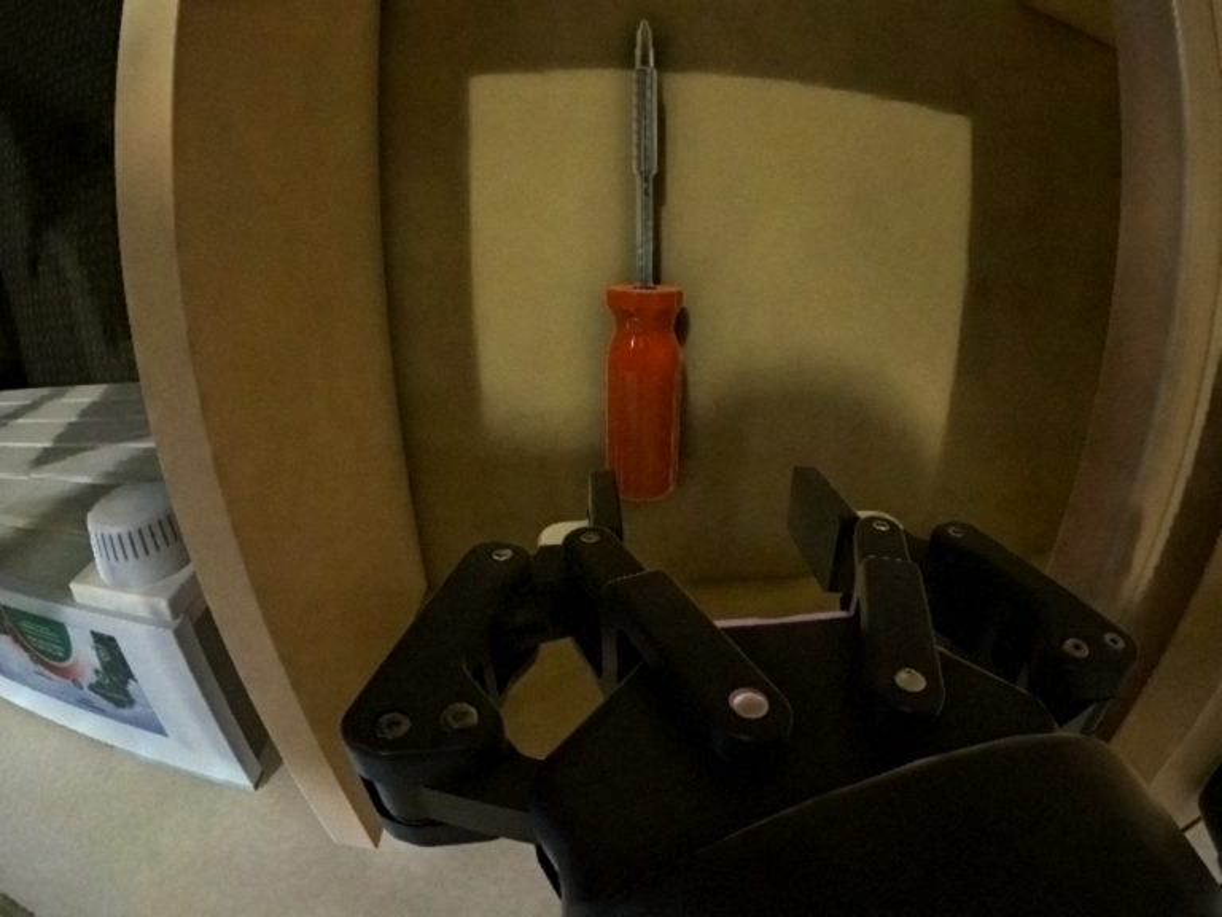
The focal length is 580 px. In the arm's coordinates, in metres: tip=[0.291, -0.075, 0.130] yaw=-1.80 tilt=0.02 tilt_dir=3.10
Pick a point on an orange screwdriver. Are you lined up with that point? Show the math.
Orange screwdriver: pixel (654, 373)
Going straight down, the gripper lands at: (674, 421)
Gap right in the picture: about -0.009 m
Gap up in the picture: about 0.022 m
Picture right, in the arm's axes = (cos(yaw), sin(yaw)) = (cos(-1.80), sin(-1.80)) = (-0.227, -0.974)
Picture up, in the arm's axes = (-sin(yaw), cos(yaw)) = (0.974, -0.227)
Move = gap right * picture right + gap up * picture up = -0.009 * (-0.227, -0.974) + 0.022 * (0.974, -0.227) = (0.023, 0.004) m
Goal = tip + move = (0.291, -0.075) + (0.023, 0.004) = (0.314, -0.071) m
Distance to move = sqrt(0.023^2 + 0.004^2) = 0.023 m
Lined up (within 0.02 m)? 0.023 >= 0.02, so no
